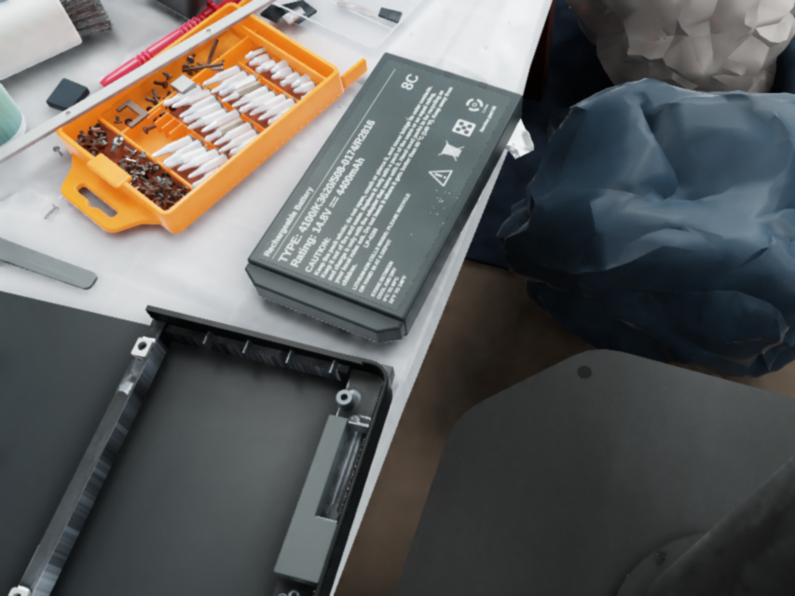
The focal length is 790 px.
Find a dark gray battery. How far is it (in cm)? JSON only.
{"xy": [406, 115], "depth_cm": 39.1}
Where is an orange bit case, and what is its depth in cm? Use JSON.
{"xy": [205, 108], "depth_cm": 40.3}
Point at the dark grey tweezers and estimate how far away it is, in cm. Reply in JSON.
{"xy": [61, 274], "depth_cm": 36.5}
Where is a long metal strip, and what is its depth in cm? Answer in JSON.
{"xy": [135, 74], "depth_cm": 40.5}
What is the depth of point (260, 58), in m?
0.422
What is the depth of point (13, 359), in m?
0.341
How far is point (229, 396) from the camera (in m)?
0.333
